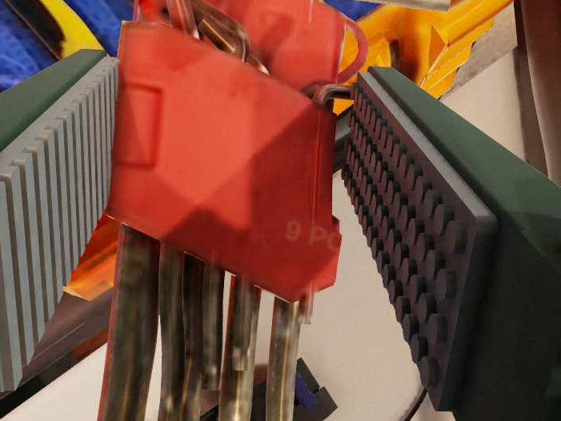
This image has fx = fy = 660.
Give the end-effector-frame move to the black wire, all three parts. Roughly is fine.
6 centimeters to the right, then 12 centimeters down, then 7 centimeters forward

